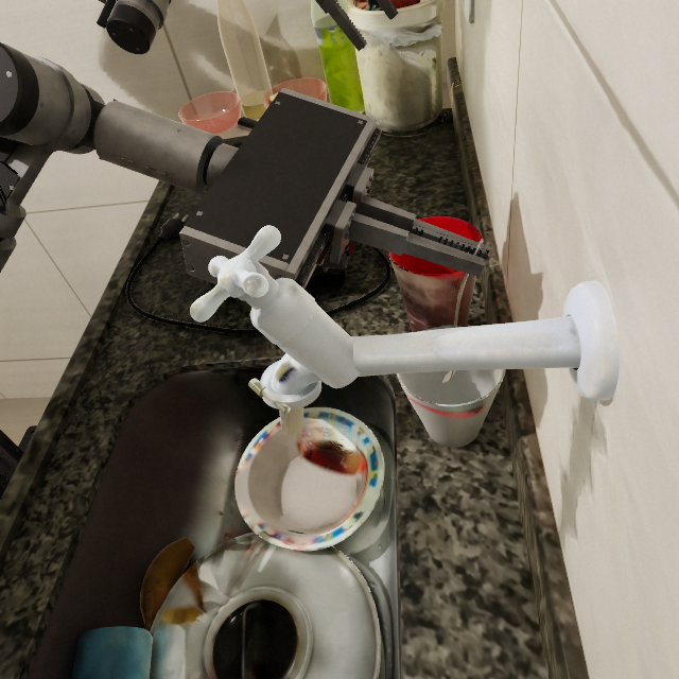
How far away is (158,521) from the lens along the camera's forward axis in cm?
66.4

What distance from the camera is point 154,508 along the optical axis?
2.189 feet

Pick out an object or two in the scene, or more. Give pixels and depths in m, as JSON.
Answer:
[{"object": "white tap cross handle", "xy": [233, 271], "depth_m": 0.248}, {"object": "black power cord", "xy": [177, 225], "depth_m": 0.860}, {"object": "white dish", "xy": [331, 477], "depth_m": 0.665}]

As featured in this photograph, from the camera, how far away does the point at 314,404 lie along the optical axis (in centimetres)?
69.9

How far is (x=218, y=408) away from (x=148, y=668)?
0.289m

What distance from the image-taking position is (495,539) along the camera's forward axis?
0.467m

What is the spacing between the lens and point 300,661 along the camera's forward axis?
510mm

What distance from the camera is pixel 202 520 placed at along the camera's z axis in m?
0.665

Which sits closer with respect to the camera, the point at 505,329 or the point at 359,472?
the point at 505,329

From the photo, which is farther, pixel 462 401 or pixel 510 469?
pixel 462 401

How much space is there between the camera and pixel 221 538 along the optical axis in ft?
2.118

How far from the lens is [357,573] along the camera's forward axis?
1.855 feet

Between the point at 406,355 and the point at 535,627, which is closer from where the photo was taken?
the point at 406,355

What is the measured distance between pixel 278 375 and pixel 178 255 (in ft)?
1.925

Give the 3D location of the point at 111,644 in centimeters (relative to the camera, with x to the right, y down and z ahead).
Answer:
(-20.2, 27.0, 50.8)

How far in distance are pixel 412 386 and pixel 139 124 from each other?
30.5 centimetres

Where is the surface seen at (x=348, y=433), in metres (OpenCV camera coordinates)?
(0.010, 0.108, 0.660)
